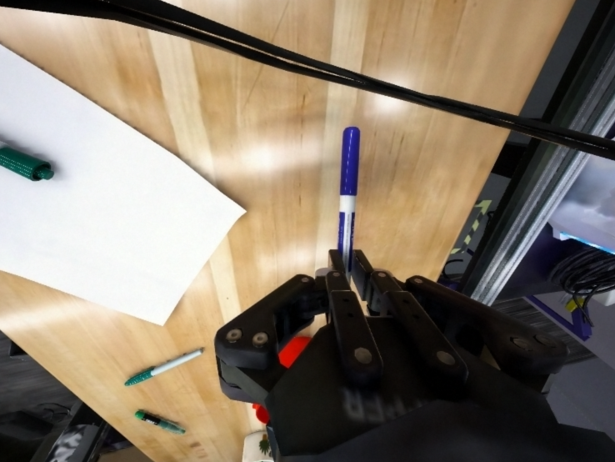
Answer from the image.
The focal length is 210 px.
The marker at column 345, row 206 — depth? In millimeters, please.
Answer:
152 mm.
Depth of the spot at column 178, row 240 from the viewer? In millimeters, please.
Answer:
227 mm.
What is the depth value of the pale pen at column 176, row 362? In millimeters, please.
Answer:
325 mm.
